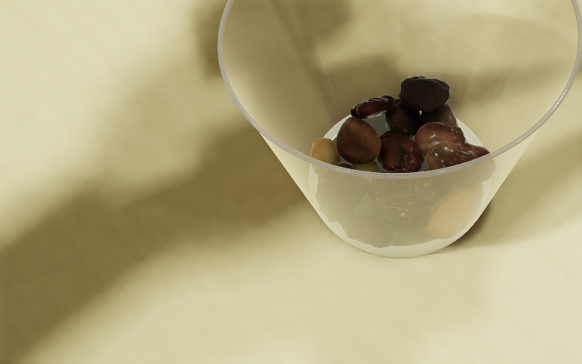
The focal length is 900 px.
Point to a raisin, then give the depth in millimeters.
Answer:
(419, 86), 275 millimeters

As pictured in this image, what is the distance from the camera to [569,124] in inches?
11.09

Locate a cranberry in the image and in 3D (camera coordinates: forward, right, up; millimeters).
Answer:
[396,146], at (272, 32, 11)

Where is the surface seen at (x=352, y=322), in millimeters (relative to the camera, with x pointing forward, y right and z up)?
(253, 17, -39)

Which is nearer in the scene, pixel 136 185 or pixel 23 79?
pixel 136 185

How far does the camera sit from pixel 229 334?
0.836 ft

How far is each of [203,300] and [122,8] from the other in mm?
126

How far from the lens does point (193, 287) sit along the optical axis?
264mm

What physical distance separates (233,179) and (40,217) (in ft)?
0.203

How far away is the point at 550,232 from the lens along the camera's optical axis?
0.858 ft

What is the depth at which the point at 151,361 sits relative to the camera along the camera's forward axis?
25.3 centimetres

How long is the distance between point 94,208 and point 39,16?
9.2 cm

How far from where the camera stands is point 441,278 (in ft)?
0.844

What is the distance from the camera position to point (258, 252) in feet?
0.881

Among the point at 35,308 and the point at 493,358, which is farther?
the point at 35,308

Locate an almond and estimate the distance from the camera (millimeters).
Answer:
[355, 133], 273 millimeters

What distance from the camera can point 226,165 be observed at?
0.287 m

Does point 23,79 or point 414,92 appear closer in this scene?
point 414,92

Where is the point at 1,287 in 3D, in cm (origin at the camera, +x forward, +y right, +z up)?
(27.1, -8.7, -3.2)

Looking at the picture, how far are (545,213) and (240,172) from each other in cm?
9.4
